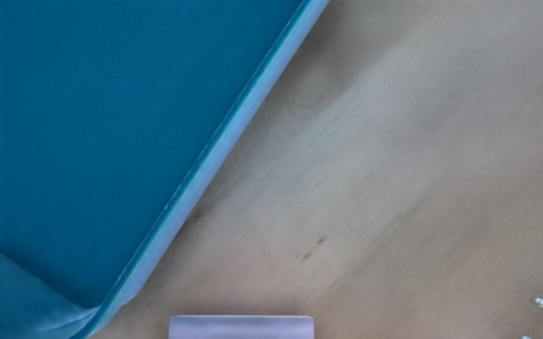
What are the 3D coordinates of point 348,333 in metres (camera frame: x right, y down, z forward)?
(0.026, 0.055, 0.192)

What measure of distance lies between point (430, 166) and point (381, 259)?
0.126ft

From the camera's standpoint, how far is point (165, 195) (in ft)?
0.655

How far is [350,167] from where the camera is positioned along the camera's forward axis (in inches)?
8.09

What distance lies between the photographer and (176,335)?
6.41 inches

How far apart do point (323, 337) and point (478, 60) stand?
0.118m

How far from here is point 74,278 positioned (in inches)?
7.58

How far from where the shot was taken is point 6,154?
0.663 ft

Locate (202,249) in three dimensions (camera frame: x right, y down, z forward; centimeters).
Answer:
(-2.4, 2.8, 19.8)

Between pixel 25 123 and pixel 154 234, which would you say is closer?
pixel 154 234

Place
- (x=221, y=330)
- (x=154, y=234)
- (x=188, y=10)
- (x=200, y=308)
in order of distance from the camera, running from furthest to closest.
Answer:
1. (x=188, y=10)
2. (x=200, y=308)
3. (x=221, y=330)
4. (x=154, y=234)

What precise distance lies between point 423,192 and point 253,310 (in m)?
0.073

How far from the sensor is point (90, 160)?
0.202 meters

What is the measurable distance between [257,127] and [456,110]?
0.074 meters

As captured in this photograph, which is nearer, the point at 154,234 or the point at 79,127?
the point at 154,234

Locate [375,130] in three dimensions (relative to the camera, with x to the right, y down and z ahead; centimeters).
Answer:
(3.8, -1.4, 20.9)

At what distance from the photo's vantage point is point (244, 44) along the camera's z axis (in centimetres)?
21.4

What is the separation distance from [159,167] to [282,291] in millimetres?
61

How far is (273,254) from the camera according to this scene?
0.649ft

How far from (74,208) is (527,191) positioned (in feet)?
0.524

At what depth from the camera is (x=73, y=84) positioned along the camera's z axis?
20.9cm

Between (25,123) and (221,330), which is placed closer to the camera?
(221,330)

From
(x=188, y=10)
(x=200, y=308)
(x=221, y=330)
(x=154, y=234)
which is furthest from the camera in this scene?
(x=188, y=10)
